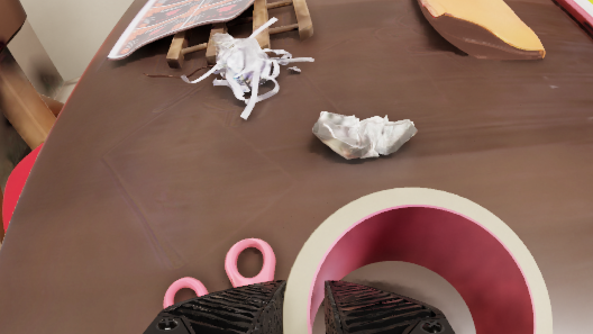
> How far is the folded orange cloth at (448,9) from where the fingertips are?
362 mm
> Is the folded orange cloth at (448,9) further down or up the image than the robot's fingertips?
up
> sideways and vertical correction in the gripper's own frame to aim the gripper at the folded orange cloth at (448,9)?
right 144 mm; up 207 mm
